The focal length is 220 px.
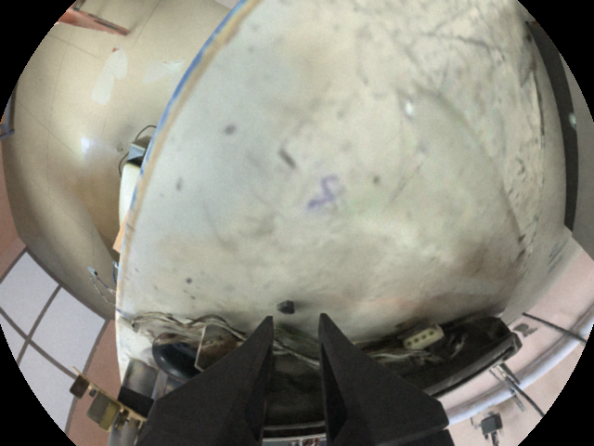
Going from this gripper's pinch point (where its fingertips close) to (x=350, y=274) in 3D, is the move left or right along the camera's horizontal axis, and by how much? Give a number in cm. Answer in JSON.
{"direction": "right", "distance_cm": 2.6}

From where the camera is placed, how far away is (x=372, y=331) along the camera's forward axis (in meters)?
0.14

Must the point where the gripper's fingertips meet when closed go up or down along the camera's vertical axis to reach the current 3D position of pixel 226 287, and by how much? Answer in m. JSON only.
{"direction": "up", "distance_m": 0.019}

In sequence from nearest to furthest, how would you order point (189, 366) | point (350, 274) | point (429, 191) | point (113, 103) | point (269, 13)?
point (269, 13) → point (429, 191) → point (350, 274) → point (189, 366) → point (113, 103)

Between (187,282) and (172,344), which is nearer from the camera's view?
(187,282)

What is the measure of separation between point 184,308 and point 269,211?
0.315ft

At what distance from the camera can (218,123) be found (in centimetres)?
6.1

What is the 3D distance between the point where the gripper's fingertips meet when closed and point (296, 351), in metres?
0.02

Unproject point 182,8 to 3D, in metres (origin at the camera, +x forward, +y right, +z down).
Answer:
(0.472, -0.465, -0.867)

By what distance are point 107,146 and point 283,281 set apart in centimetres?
128.3

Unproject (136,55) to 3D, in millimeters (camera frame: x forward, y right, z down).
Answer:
(557, -707, -739)

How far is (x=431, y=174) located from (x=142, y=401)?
349 mm

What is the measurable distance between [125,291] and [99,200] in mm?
1416

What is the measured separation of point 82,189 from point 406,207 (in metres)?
1.68

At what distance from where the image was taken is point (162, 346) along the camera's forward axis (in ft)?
0.42

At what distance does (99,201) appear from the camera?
0.96 metres

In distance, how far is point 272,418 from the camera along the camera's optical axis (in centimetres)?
7.7

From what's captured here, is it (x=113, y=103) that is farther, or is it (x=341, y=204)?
(x=113, y=103)

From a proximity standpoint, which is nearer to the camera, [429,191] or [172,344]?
[429,191]

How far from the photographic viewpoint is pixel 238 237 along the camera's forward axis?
86 mm

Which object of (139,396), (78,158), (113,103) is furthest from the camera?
(78,158)

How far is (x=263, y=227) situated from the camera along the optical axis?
0.08m

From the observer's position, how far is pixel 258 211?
0.261 feet

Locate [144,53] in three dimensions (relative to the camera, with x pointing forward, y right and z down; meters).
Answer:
(0.560, -0.662, -0.735)

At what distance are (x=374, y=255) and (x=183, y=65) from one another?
3.215 ft

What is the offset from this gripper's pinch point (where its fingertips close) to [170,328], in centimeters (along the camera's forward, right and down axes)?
(3.5, -10.2, 3.3)

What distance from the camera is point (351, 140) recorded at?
0.212 ft
